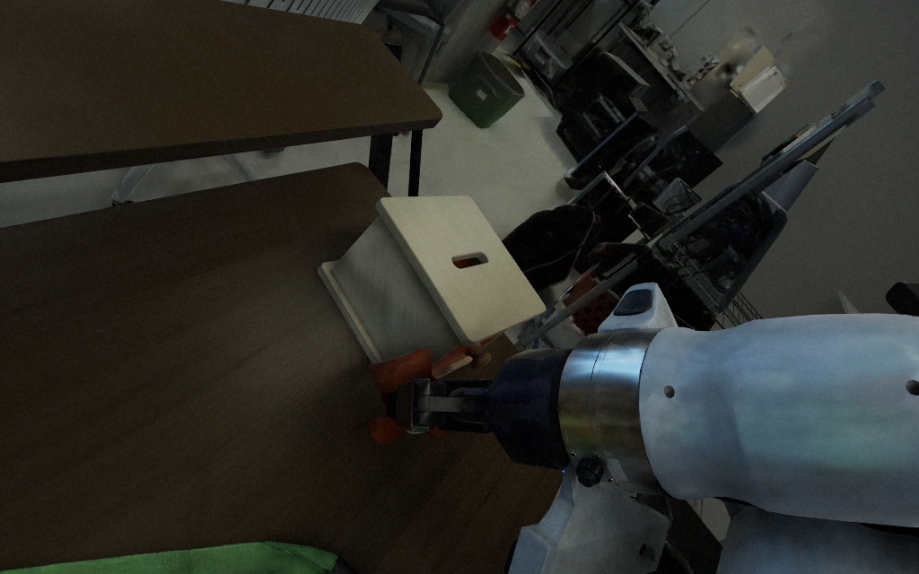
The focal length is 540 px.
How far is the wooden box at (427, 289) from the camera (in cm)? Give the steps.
Actual size ≈ 17.1 cm
Opposite edges: (377, 216), (481, 367)
Apparent size = √((481 - 377)² + (367 - 216)²) = 183 px
Distance from the camera = focal length · actual size / apparent size = 540 · 17.1 / 183 = 50.5 cm
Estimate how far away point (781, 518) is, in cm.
25.2
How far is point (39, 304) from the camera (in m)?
0.346
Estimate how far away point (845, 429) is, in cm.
19.9
